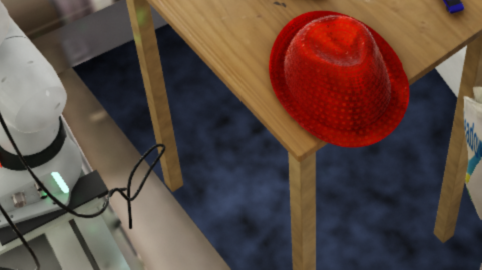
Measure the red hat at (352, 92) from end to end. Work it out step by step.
Actual size ≈ 25.5 cm
Edges: (285, 26), (391, 131)
Size in the image = √((391 − 285)² + (131 − 26)²) = 149 px
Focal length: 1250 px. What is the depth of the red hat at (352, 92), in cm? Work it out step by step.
Depth = focal length × actual size / size in the image = 1250 × 25.5 / 149 = 213.9 cm
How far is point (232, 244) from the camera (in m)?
2.947
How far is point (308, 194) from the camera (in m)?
2.199
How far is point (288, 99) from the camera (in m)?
2.037
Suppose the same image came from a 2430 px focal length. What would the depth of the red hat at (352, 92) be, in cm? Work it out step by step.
Depth = focal length × actual size / size in the image = 2430 × 25.5 / 149 = 415.9 cm
